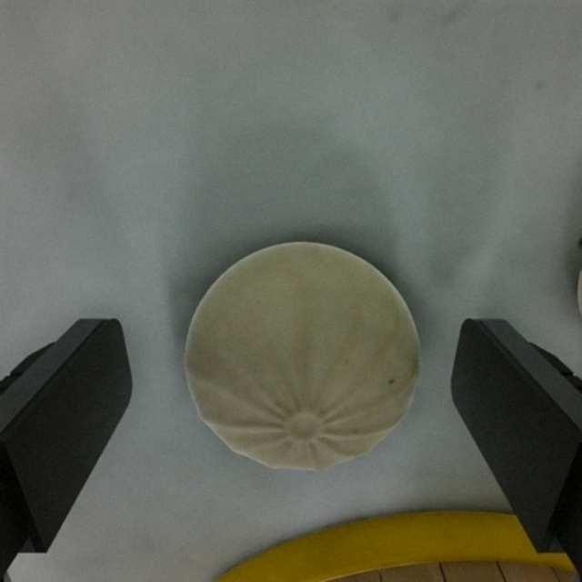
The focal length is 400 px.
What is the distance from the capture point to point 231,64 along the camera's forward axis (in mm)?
83

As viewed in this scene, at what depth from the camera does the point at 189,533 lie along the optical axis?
5.56 inches

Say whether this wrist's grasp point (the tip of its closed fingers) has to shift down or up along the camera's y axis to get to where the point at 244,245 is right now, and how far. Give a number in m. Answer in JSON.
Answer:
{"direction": "up", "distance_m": 0.024}

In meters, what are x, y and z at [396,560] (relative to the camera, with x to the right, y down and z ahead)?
(0.032, 0.083, 0.124)

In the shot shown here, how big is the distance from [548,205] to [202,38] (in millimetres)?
85

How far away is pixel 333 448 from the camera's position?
0.250 feet

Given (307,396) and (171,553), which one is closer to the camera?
(307,396)

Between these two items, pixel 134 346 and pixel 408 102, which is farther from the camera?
pixel 134 346

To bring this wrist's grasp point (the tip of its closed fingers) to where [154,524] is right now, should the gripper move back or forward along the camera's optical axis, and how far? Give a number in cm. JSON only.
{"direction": "forward", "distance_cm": 4.7}

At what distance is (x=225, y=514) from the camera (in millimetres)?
138

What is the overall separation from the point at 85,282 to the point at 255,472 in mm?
78

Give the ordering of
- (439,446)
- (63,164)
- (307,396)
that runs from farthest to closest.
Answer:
1. (439,446)
2. (63,164)
3. (307,396)

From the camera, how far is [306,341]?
0.070 meters

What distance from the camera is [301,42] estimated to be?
3.20 inches

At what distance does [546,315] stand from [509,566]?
3.11 inches

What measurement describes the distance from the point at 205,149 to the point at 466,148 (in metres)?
0.058

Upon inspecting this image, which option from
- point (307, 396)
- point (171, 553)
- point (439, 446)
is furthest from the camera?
point (171, 553)

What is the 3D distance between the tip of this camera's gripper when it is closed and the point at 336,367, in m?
0.023

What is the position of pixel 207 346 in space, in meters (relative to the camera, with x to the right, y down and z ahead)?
(-0.016, 0.011, 0.077)

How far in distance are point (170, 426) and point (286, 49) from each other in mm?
104

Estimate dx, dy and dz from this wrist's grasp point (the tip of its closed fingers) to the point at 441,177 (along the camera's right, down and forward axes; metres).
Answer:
(0.034, -0.039, 0.000)

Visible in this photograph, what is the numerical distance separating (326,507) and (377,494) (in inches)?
0.71

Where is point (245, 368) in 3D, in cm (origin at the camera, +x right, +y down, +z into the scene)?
(-0.8, 1.4, 7.2)

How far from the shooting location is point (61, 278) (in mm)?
102

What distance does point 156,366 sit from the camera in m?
0.113

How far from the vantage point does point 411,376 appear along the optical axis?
0.260ft
